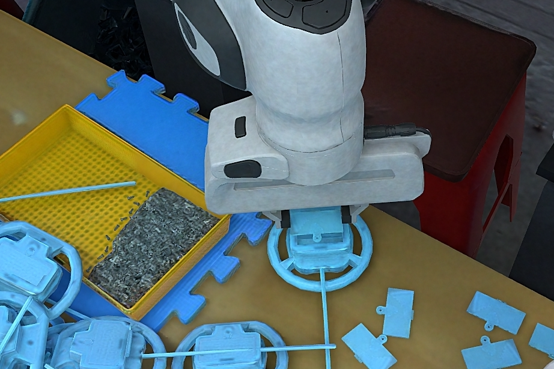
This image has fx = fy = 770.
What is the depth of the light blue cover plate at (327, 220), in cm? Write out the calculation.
True size ≈ 5.2 cm
Opposite edges: (290, 226), (343, 225)
Size in the image = sqrt((343 - 290)^2 + (226 - 225)^2) = 53 px
Depth = focal length * true size / size in the image = 770 * 5.2 / 53 = 75.5 cm
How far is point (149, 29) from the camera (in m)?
1.104
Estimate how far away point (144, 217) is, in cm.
81.1
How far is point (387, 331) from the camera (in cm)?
75.3
